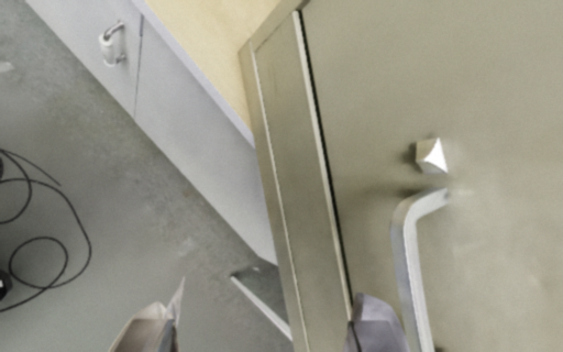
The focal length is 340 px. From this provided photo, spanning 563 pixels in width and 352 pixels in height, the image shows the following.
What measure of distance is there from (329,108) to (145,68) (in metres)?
0.431

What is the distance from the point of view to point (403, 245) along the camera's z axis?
5.68 inches

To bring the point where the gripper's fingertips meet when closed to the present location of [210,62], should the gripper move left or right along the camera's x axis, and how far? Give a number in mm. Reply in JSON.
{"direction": "left", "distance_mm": 68}

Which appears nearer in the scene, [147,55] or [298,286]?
[298,286]

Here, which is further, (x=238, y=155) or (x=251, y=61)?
(x=238, y=155)

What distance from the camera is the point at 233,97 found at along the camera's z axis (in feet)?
1.140

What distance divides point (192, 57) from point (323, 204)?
198 mm

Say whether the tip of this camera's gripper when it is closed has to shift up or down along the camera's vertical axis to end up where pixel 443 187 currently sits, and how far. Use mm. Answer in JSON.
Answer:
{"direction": "up", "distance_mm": 28}

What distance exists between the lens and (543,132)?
0.380 ft

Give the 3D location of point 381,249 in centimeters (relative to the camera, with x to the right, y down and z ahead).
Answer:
(6.1, 4.5, 20.7)

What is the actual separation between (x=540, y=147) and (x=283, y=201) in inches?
8.82

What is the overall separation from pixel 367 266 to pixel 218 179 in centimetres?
57.7

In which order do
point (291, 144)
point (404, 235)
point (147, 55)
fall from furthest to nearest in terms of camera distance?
point (147, 55) > point (291, 144) > point (404, 235)

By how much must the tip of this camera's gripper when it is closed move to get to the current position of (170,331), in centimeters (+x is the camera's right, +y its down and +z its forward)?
(-1.6, -0.6, -1.6)

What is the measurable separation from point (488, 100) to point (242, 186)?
21.25 inches

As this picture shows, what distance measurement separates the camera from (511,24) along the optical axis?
4.65 inches

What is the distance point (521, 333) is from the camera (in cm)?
13.7

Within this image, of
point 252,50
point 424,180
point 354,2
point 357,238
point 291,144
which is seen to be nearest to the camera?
point 424,180

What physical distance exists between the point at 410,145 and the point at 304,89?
102mm

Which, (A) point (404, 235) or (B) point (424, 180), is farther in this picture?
(B) point (424, 180)

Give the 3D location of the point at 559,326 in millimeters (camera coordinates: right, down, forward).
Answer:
(102, 55, 123)

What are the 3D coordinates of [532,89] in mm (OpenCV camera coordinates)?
(87, -30, 116)

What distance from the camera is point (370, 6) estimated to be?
17.7cm

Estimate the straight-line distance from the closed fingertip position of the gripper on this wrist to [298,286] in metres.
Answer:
0.263

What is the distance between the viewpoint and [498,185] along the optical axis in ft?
0.438

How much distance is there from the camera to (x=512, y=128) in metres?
0.124

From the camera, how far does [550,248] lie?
0.121 meters
